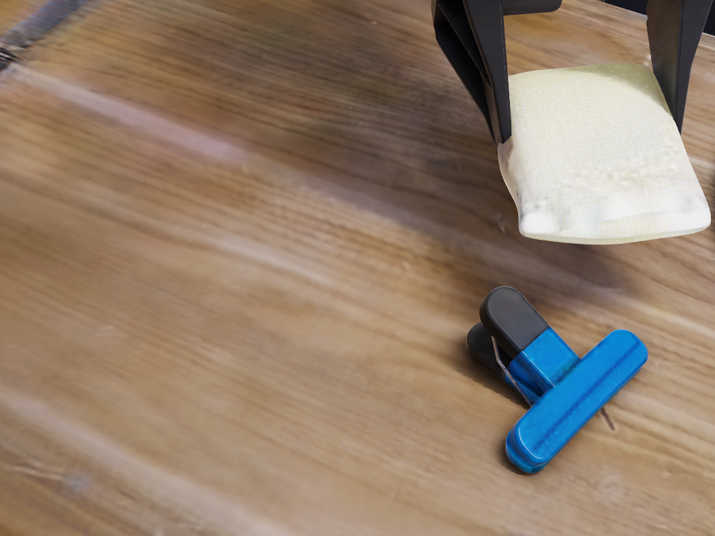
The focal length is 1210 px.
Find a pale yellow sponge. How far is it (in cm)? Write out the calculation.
Position in the image: (564, 159)
Edges: (499, 166), (683, 144)
Span in the image = √((683 − 499)² + (166 − 144)²) = 185 px
Actual span ≈ 8.0 cm
Depth = focal length × actual span / span in the image = 1210 × 8.0 / 185 = 52.3 cm
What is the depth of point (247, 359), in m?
0.521
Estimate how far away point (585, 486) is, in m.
0.480
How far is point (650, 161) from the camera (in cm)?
51.6
